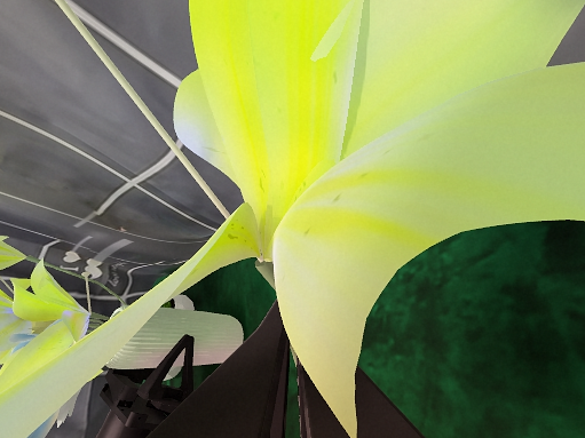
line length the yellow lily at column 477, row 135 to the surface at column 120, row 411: 16 inches.
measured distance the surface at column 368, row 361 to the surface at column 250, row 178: 12 inches.
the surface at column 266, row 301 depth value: 17 inches.
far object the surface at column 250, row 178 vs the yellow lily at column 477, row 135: The surface at column 250, row 178.
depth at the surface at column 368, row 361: 12 inches.
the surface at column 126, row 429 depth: 12 inches.
